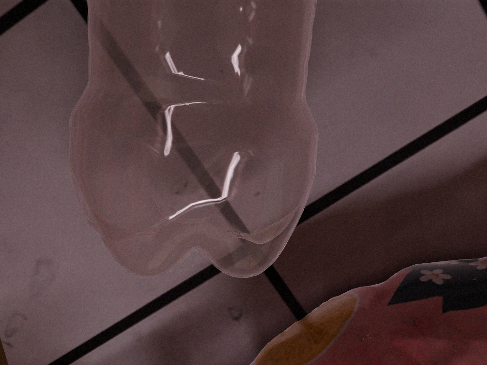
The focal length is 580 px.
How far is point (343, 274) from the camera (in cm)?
19.6
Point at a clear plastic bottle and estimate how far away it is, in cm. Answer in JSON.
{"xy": [176, 131], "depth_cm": 11.9}
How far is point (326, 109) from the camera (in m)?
0.180
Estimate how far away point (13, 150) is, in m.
0.184
